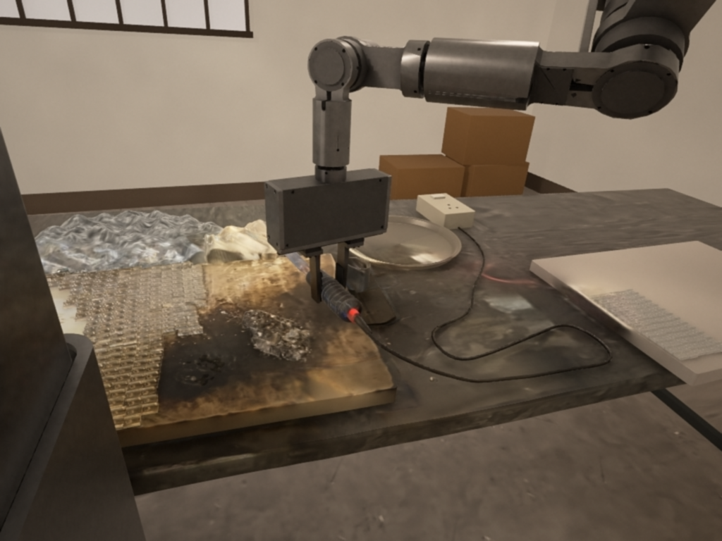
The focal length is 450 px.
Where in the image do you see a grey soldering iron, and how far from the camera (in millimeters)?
[344, 311], 601 millimeters

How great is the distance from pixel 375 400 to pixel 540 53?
0.423 metres

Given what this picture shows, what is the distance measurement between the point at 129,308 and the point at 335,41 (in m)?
0.459

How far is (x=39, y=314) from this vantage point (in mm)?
199

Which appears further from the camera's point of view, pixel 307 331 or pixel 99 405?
pixel 307 331

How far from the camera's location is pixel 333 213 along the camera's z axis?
1.913 ft

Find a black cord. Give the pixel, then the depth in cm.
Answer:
(399, 356), 54.6 cm

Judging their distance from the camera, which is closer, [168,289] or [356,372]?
[356,372]

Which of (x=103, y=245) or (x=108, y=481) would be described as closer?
(x=108, y=481)

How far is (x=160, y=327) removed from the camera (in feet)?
2.028

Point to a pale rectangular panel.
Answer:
[670,325]

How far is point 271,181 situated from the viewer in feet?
1.836

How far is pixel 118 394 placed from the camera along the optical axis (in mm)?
508

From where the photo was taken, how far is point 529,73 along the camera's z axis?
46.2cm

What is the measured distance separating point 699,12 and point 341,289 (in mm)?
482

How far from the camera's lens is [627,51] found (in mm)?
436

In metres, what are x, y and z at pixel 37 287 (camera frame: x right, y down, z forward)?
(-0.142, 0.008, 0.199)

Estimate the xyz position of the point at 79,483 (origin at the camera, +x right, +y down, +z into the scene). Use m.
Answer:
(-0.127, 0.097, 0.205)

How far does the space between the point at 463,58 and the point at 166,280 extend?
54.6 cm

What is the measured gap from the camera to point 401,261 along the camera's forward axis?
0.899 metres
